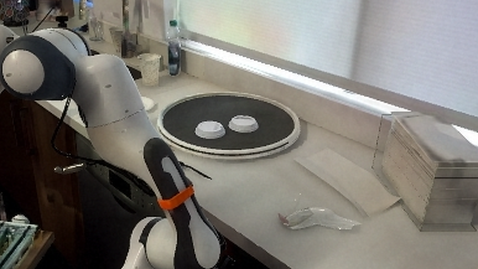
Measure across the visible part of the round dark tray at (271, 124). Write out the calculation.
Real span: about 44.7 cm
Edges: (157, 125), (299, 125)
Apparent span = 299 - 157 = 142 px
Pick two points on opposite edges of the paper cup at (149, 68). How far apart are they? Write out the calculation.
Real span: about 13.1 cm
Edges: (149, 53), (149, 85)
Apparent span = 85 - 53 = 32 px
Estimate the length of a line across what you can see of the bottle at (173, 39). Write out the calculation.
Real span: about 22.5 cm
Edges: (173, 20), (173, 75)
Apparent span = 75 - 20 = 55 px
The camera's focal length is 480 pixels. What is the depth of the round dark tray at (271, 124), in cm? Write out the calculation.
Distance = focal length * real span / apparent span = 480 * 44.7 / 142 = 151.1 cm
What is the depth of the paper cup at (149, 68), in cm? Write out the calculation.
Distance = focal length * real span / apparent span = 480 * 13.1 / 32 = 196.5 cm
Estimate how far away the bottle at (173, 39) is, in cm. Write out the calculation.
Distance = focal length * real span / apparent span = 480 * 22.5 / 55 = 196.4 cm
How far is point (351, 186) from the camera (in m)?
1.24
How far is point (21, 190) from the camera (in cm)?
240.6
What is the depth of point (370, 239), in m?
1.05
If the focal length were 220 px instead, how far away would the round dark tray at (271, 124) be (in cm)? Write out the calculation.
Distance = focal length * real span / apparent span = 220 * 44.7 / 142 = 69.3 cm
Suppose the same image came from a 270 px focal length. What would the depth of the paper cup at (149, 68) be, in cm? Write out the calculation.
Distance = focal length * real span / apparent span = 270 * 13.1 / 32 = 110.5 cm
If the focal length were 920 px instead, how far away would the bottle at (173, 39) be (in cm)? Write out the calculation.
Distance = focal length * real span / apparent span = 920 * 22.5 / 55 = 376.4 cm
